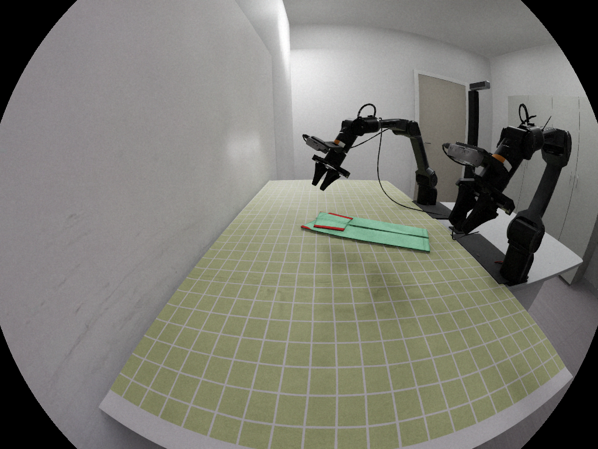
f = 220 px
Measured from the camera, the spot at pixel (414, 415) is 173 mm away.
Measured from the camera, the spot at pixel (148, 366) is 238 mm away.
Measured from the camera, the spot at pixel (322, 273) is 484 mm away.
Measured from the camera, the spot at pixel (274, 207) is 908 mm away.
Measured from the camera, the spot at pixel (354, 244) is 598 mm away.
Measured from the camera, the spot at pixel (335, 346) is 301 mm away.
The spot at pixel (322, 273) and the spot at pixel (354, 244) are 162 mm apart.
